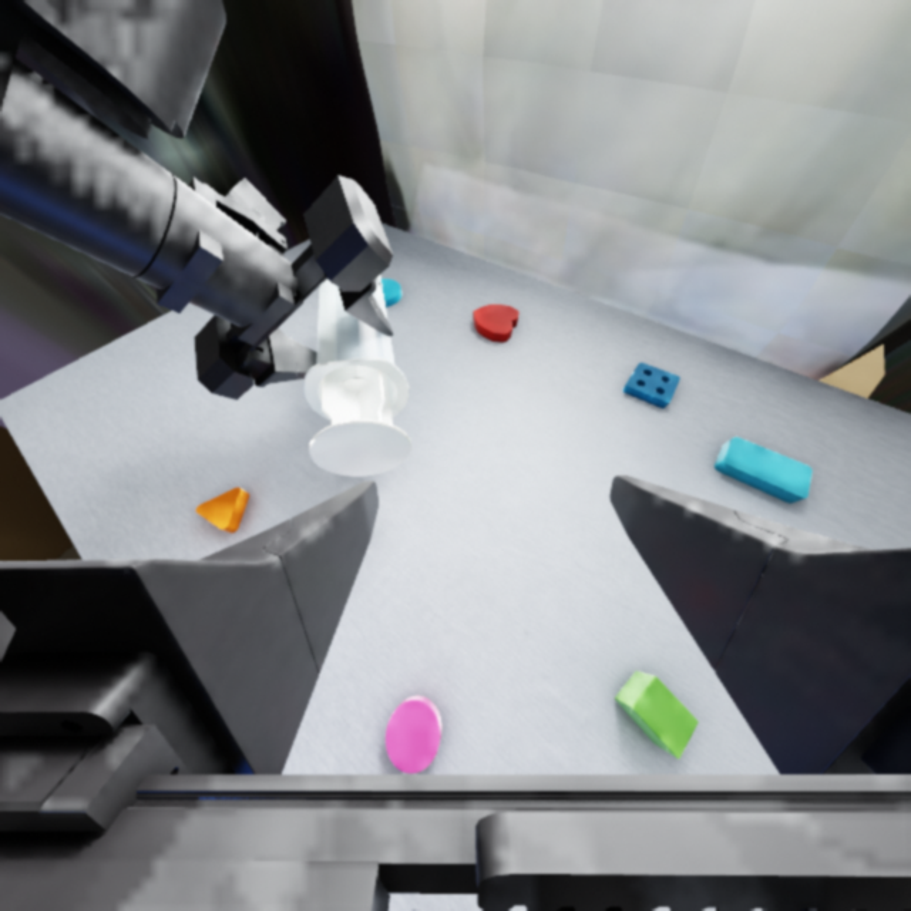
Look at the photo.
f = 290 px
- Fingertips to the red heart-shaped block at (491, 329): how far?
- 32.1 cm.
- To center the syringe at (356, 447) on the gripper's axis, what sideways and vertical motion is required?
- Left by 8.7 cm; down by 2.2 cm.
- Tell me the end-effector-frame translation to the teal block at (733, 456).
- Right by 24.5 cm; down by 5.2 cm; forward by 16.0 cm.
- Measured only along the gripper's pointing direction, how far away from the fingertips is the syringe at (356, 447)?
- 10.2 cm.
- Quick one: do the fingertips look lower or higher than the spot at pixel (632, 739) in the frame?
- Higher.
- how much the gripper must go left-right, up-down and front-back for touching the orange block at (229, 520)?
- Left by 21.6 cm; down by 9.9 cm; forward by 12.0 cm.
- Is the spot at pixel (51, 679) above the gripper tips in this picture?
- No.
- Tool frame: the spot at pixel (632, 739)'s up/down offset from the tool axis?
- Down by 19.0 cm.
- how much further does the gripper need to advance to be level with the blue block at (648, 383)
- 23.8 cm.
